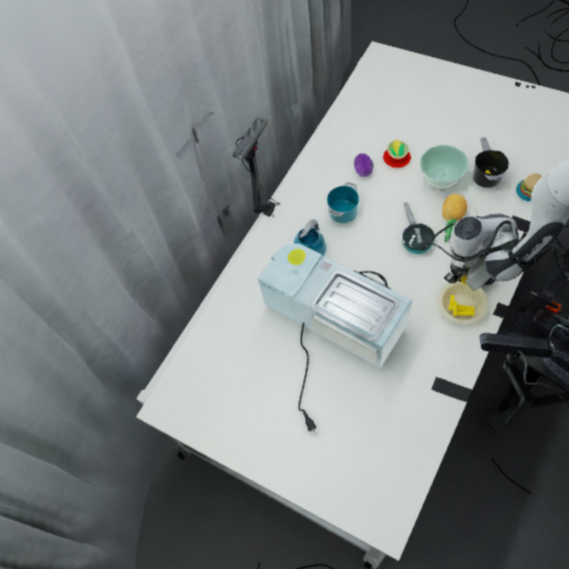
Q1. Which would the camera see as farther away: the green bowl at 434,163 or the light blue toaster oven at 299,288? Reply in plain English.
A1. In this photo, of the green bowl at 434,163 and the light blue toaster oven at 299,288, the more distant one is the green bowl.

Q2. The metal tray at 349,296 closer than the spot at pixel 145,347?
A2. yes

Q3. How far off is the beige dish at 465,297 from whoever took this picture? Reply in plain English.
A3. Along the camera's viewing axis, the beige dish at 465,297 is 2.1 m out.

Q4. What's the spatial distance between the beige dish at 465,297 and the green bowl at 434,163? Reply in plain English.
A4. The distance from the beige dish at 465,297 to the green bowl at 434,163 is 0.6 m.

